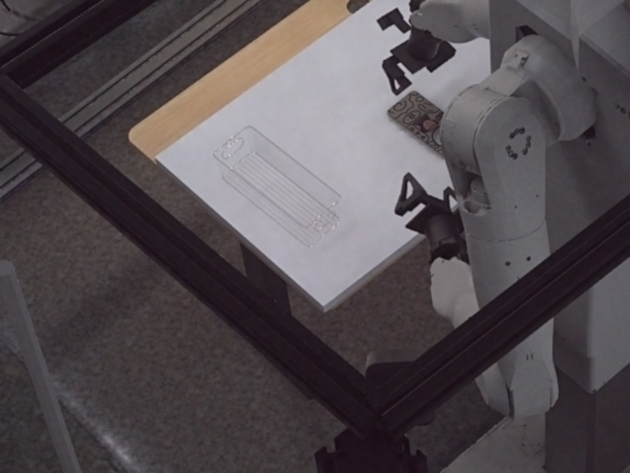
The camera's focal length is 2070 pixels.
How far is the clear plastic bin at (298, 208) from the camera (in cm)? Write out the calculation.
Real size: about 27.2 cm
Edges: (225, 142), (332, 228)
Apparent size = sqrt((332 - 225)^2 + (228 - 142)^2) = 137 px
Depth = focal length * real size / apparent size = 2070 * 27.2 / 137 = 411.0 cm
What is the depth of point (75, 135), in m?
2.25
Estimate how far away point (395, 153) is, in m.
3.95
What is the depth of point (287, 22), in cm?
419.9
